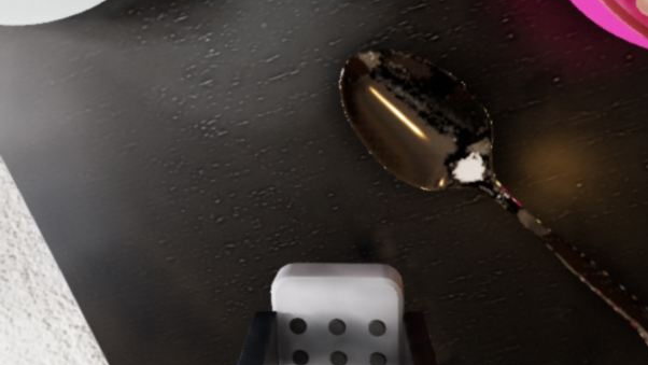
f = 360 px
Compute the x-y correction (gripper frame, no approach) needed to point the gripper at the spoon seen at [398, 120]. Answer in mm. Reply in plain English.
The alignment correction needed for the spoon seen at [398, 120] in the gripper's own frame is 24 millimeters right and 65 millimeters up.
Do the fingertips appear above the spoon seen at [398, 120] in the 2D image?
No.
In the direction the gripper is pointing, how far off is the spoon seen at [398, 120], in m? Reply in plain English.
Ignoring sideways offset, the spoon seen at [398, 120] is ahead of the fingertips along the gripper's pointing direction by 0.041 meters.
